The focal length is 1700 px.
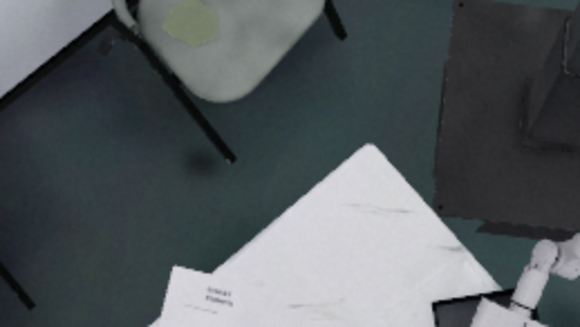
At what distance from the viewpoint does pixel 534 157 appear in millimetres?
4218

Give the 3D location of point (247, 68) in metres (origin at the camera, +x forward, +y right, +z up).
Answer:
(4.136, -0.103, 0.232)

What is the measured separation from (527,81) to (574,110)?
1.192ft

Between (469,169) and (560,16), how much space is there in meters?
0.468

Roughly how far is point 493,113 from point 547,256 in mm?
829

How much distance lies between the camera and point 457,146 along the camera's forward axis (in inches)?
166.39

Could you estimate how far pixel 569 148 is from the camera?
4210mm

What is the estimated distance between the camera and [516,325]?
3480 mm

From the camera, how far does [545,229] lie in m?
4.332

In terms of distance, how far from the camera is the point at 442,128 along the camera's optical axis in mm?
4237

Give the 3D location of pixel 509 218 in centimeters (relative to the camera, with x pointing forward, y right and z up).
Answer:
(418.4, 54.3, -13.6)

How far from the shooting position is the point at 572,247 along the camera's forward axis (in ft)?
11.454

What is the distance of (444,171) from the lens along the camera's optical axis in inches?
165.83

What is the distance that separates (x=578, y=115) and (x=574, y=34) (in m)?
0.426

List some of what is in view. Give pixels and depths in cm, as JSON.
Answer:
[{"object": "flat olive-green sheet", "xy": [193, 32], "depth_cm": 414.7}]
